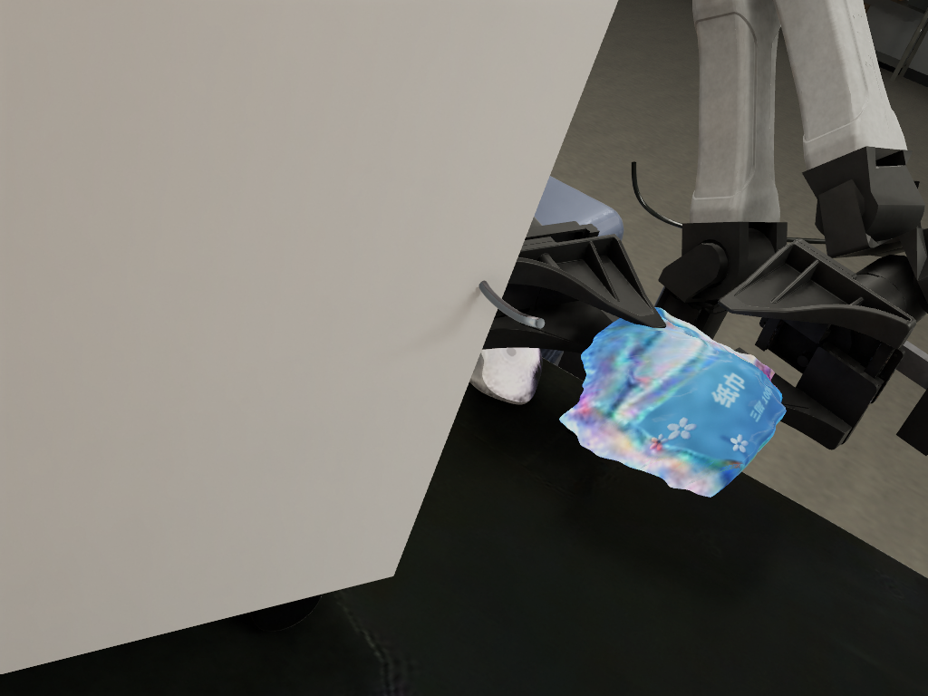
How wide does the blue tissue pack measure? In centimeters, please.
Something like 13.0 cm.
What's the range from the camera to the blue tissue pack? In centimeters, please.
The depth is 66.3 cm.
